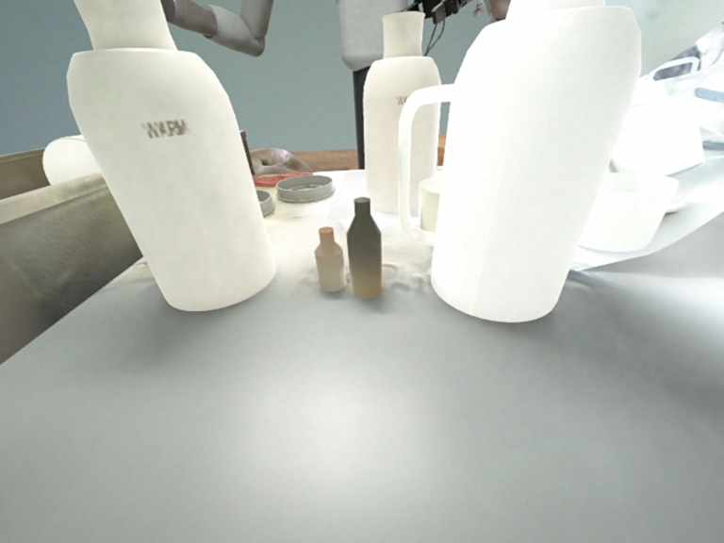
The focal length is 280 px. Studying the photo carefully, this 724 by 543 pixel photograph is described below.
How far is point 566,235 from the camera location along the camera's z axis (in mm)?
225

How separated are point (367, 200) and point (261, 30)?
954mm

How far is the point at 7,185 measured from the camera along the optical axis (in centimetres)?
65.1

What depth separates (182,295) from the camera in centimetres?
29.8

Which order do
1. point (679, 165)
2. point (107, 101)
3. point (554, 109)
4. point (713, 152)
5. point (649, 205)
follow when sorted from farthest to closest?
point (713, 152) → point (679, 165) → point (649, 205) → point (107, 101) → point (554, 109)

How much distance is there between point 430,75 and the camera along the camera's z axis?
1.358ft

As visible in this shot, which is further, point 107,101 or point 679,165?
point 679,165

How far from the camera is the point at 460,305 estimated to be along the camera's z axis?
0.284 meters

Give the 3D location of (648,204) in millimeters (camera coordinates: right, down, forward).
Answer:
(299, -71, 297)

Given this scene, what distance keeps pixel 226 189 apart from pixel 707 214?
49.1 centimetres

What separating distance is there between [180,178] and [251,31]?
3.017 ft

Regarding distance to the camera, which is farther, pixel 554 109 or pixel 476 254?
pixel 476 254

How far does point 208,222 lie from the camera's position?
0.267m

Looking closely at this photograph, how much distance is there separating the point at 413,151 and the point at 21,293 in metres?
0.516

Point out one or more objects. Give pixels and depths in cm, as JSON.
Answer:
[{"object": "dark bottle", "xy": [369, 267], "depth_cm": 29.0}, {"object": "grey ring", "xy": [304, 187], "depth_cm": 66.9}, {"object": "small bottle", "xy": [332, 249], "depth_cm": 30.3}]

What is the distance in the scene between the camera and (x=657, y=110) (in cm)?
39.8

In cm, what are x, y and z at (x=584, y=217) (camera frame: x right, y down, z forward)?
(17.8, -4.3, 22.6)

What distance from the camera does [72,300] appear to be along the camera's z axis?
1.139ft
